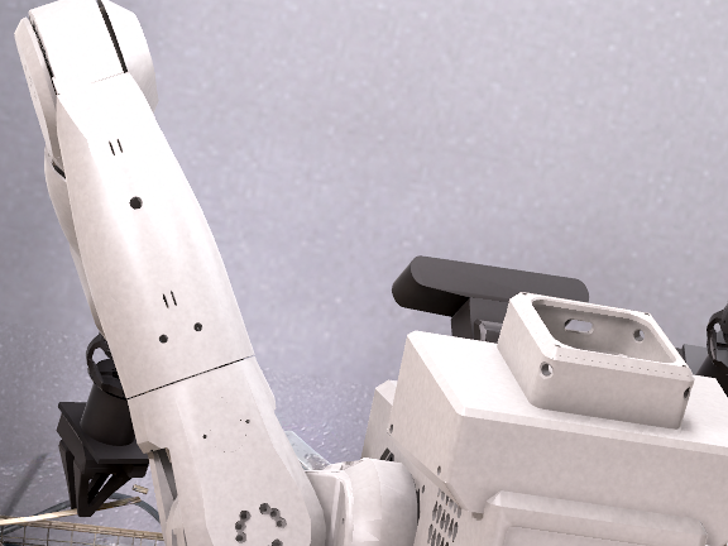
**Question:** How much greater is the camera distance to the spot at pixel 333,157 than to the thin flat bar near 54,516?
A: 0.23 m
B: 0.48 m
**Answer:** B: 0.48 m

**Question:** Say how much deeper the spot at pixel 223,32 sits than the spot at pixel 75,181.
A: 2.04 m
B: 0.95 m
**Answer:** B: 0.95 m

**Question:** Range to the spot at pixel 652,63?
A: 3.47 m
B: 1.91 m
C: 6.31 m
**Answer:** A: 3.47 m

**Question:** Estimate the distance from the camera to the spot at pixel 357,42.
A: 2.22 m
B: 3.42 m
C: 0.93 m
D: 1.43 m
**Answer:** B: 3.42 m

